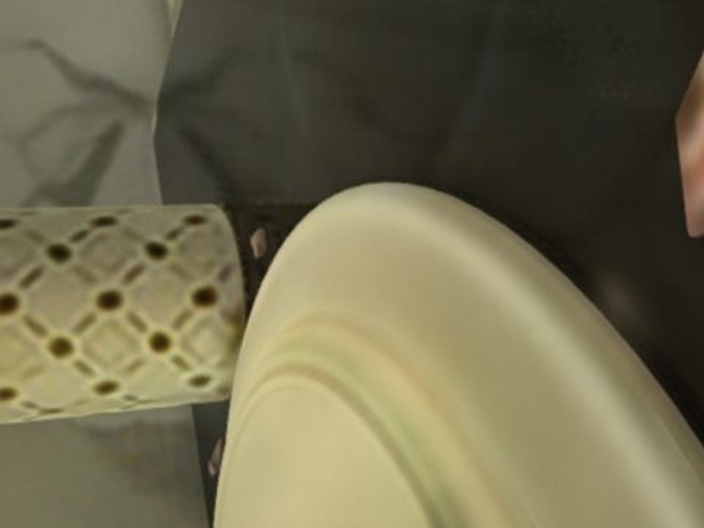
The distance from the camera to the point at x=681, y=446 is 128 millimetres.
Measured from the camera, the closer of the point at x=351, y=445 and the tall cream cup at x=62, y=349 is the point at x=351, y=445.
From where the picture was taken, the point at x=583, y=464 is about 142 millimetres away.
The straight-line distance between the point at x=255, y=490 and the tall cream cup at x=62, y=349 is 92 millimetres.
